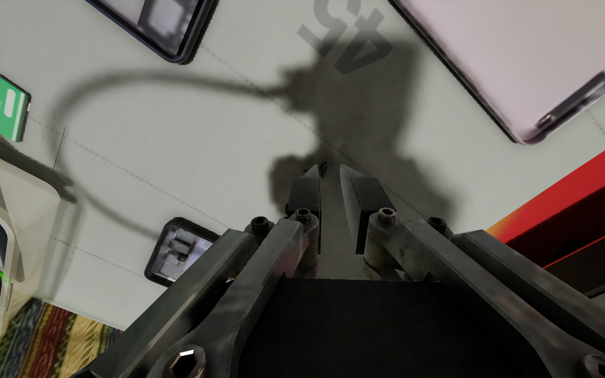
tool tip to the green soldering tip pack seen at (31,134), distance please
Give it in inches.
7.3
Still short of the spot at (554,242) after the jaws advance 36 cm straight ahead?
no
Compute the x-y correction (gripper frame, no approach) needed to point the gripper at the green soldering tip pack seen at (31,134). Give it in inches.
left: 7.2, up: 0.7
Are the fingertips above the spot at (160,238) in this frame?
yes
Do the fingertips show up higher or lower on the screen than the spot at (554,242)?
higher
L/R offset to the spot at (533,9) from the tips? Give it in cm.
right: 8.9
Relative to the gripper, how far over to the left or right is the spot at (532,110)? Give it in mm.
right: 109
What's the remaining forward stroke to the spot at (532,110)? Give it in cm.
0.7
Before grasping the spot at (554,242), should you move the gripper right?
yes
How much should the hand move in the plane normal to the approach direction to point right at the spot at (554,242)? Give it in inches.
right: 14.8, down: 7.4
